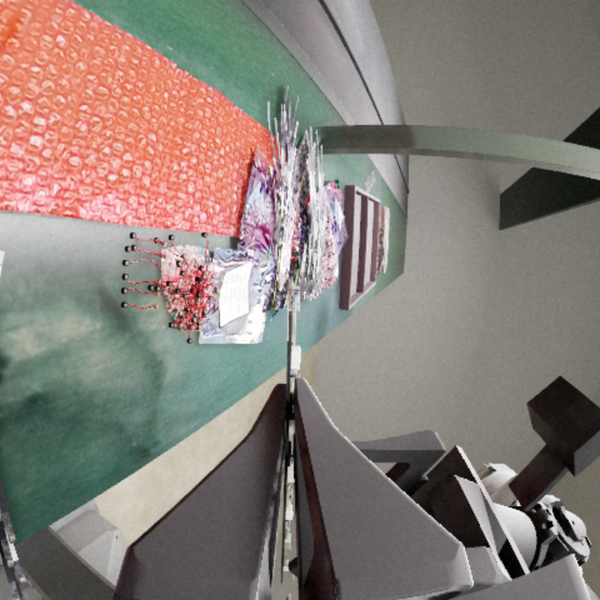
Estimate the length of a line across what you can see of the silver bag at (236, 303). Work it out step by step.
Physical size ≈ 9.9 cm
Edge pixels: (230, 343), (246, 251)
Apparent size = √((246 − 230)² + (343 − 251)²) = 93 px
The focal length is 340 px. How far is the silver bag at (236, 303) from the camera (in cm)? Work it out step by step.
Distance = focal length × physical size ÷ apparent size = 340 × 9.9 ÷ 93 = 36.2 cm
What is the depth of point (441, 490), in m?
0.139
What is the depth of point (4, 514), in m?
0.125
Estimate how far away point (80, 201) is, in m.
0.178
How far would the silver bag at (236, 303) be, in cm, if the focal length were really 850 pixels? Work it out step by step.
Distance = focal length × physical size ÷ apparent size = 850 × 9.9 ÷ 93 = 90.5 cm
